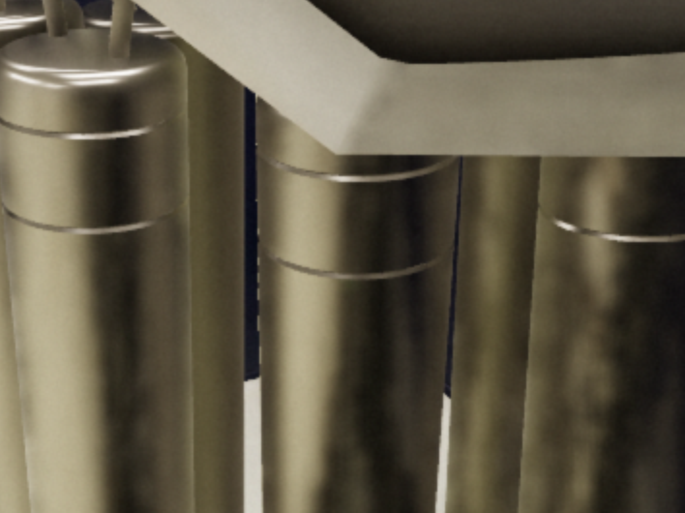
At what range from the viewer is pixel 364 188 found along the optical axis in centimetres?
8.4

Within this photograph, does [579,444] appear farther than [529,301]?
No

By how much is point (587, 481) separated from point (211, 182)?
0.184 ft

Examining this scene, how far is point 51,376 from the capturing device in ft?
0.315

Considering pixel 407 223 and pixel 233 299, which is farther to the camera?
pixel 233 299

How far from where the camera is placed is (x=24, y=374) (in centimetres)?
9.9

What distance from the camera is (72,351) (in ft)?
0.310

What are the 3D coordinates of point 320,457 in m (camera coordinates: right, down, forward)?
(-0.002, 0.016, 0.093)

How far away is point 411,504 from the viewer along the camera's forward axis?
3.82 inches

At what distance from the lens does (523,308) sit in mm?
141

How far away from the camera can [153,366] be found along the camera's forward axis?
97 mm

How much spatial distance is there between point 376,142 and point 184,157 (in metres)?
0.070

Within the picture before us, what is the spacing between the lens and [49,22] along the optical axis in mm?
94

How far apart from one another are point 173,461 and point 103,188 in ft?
0.088

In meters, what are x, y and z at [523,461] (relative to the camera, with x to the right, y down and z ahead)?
(0.016, 0.019, 0.108)

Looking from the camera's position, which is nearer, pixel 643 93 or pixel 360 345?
pixel 643 93

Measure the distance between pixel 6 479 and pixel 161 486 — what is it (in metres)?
0.029
